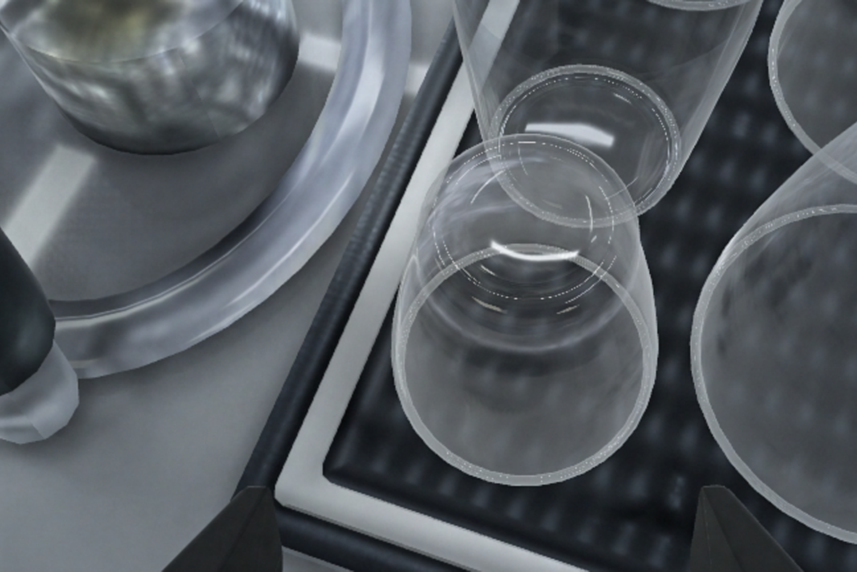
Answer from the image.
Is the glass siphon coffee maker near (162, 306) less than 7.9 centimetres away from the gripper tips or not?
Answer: nope
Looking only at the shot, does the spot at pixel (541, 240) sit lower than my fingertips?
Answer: nope
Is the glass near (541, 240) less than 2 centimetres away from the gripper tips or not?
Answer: nope
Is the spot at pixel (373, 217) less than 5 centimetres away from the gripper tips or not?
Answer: nope
